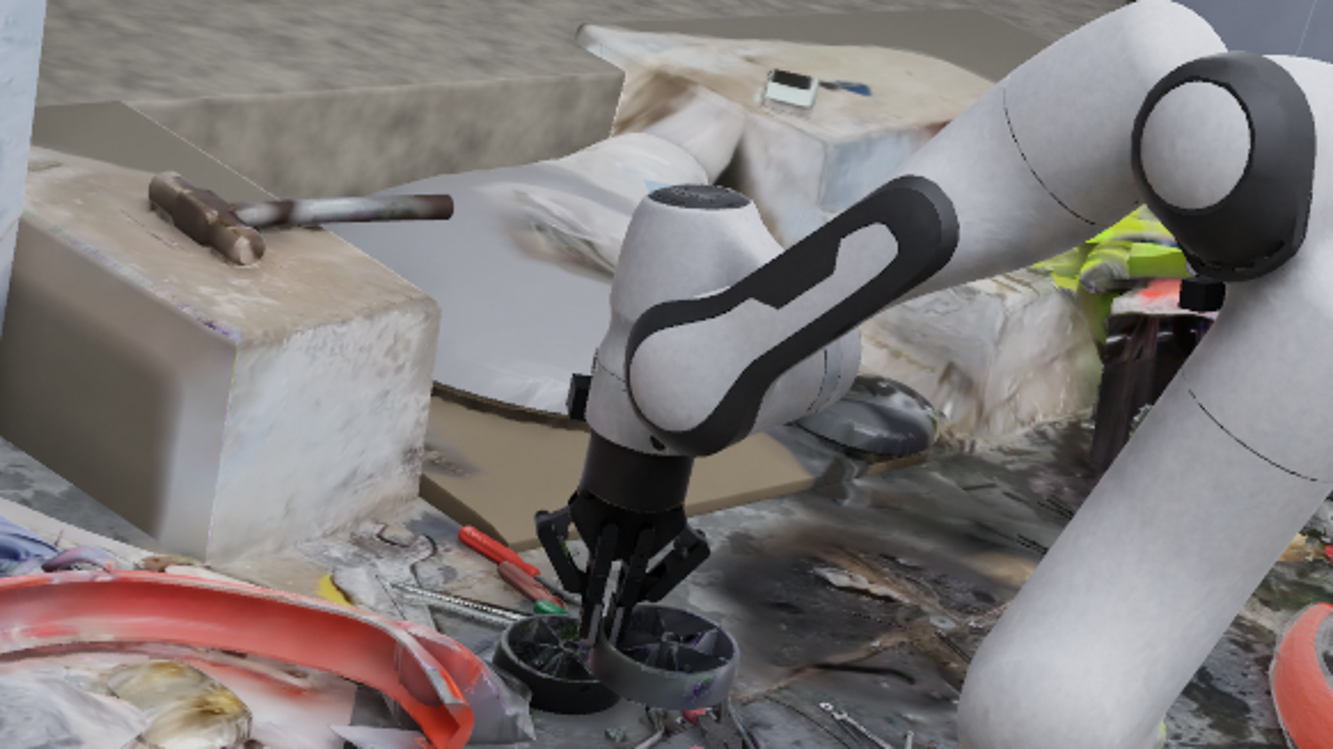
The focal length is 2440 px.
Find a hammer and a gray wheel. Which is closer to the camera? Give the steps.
Hammer: at (204, 223), depth ≈ 209.4 cm
Gray wheel: at (706, 665), depth ≈ 178.2 cm
Comparison: 178.2 < 209.4
Closer: gray wheel
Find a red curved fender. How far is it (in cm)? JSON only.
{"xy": [221, 617], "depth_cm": 190.4}
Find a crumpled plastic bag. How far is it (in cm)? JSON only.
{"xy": [30, 740], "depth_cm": 169.4}
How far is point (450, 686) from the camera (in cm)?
181.8
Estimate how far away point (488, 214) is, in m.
2.57
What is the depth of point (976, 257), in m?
1.45
